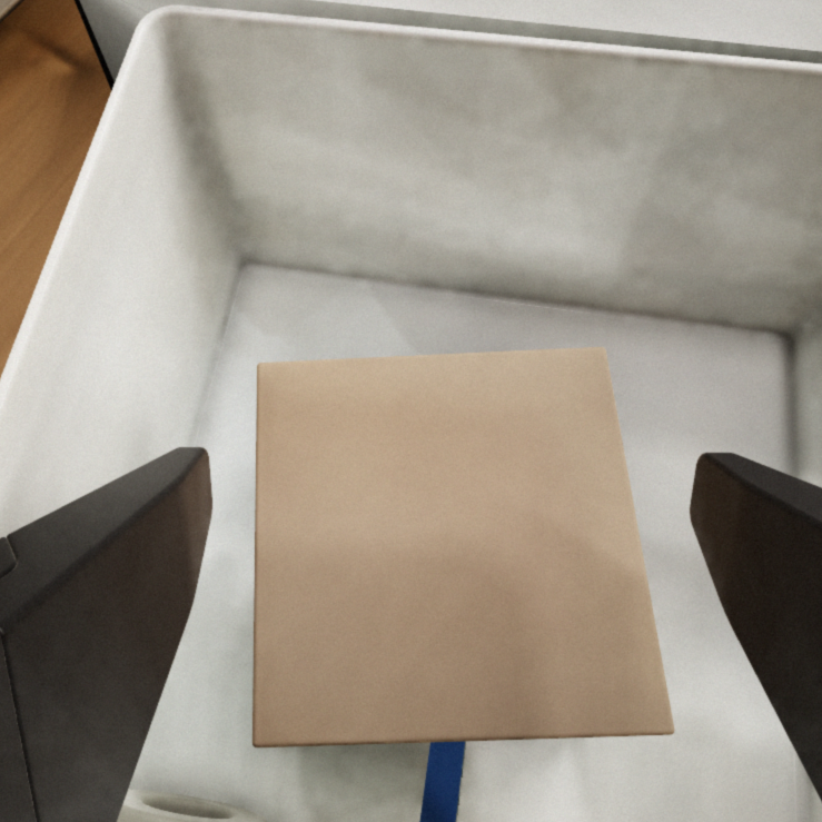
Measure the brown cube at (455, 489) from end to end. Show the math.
Actual size ≈ 5.8 cm
Endpoints: (451, 353), (463, 741)
Apparent size = sqrt((463 - 451)^2 + (741 - 353)^2) = 388 px
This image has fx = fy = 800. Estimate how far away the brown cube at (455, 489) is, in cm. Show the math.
Distance = focal length * actual size / apparent size = 800 * 5.8 / 388 = 12.0 cm
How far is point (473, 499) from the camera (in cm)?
12.4
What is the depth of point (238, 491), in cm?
18.4
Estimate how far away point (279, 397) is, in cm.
13.2
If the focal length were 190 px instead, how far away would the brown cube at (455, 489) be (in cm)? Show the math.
Distance = focal length * actual size / apparent size = 190 * 5.8 / 388 = 2.8 cm
